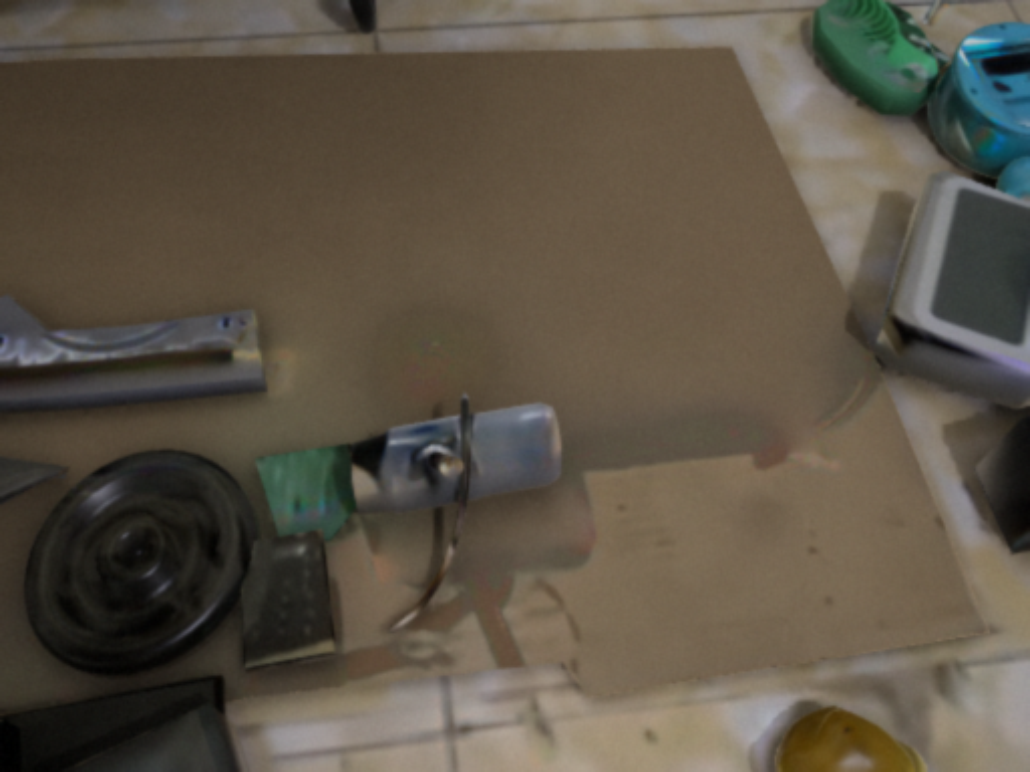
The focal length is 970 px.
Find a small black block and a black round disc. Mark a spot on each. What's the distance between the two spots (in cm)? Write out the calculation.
Small black block: at (294, 626), depth ~ 46.9 cm
Black round disc: at (169, 559), depth ~ 47.9 cm
Gap in the image plane ~ 7.0 cm
Depth gap = 47.9 - 46.9 = 1.0 cm
Straight-line distance = sqrt(gap in the image plane**2 + depth gap**2) = sqrt(7.0**2 + 1.0**2) = 7.1 cm
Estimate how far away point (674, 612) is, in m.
0.496
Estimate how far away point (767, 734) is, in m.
0.472
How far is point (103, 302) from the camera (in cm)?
57.1
